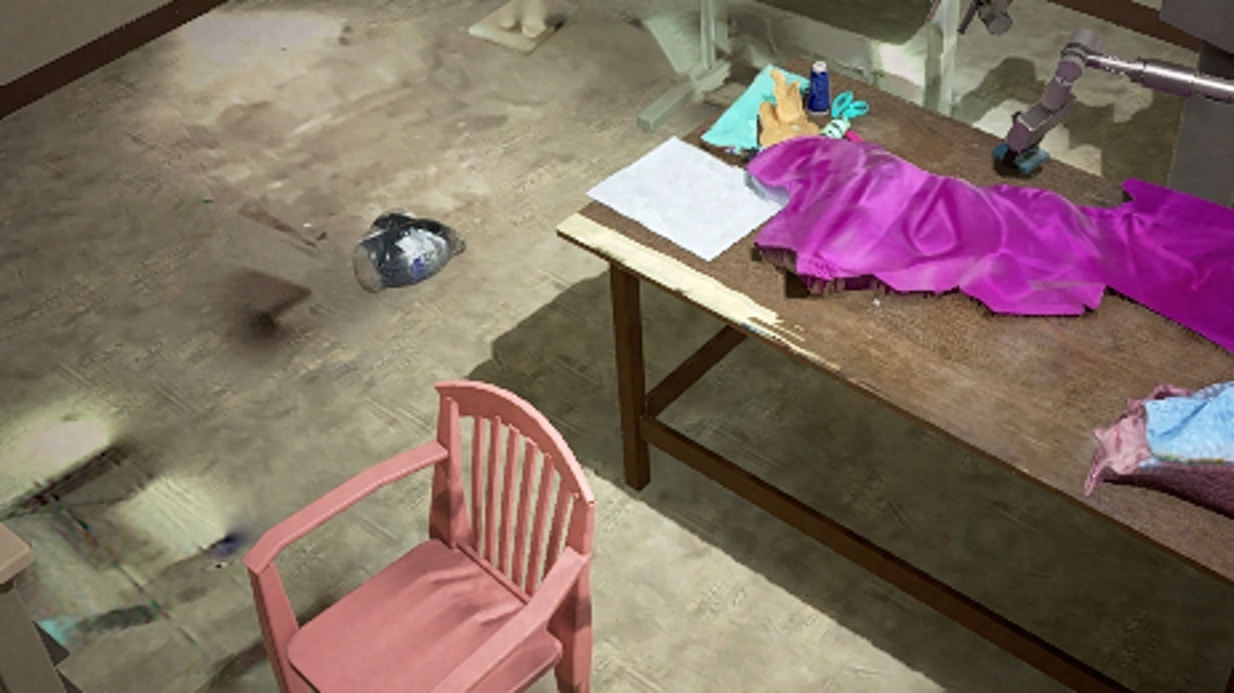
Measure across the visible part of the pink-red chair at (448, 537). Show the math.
True span ≈ 62.0 cm
Edges: (261, 537), (591, 537)
Span in pixels = 591 − 261 = 330 px
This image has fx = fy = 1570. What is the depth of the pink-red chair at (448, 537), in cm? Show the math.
Distance from the camera = focal length × true span / span in pixels = 1570 × 62.0 / 330 = 295.0 cm
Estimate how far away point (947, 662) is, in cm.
342.4
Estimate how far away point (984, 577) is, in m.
3.597
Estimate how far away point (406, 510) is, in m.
3.797
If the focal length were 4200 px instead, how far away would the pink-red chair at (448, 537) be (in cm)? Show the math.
Distance from the camera = focal length × true span / span in pixels = 4200 × 62.0 / 330 = 789.1 cm
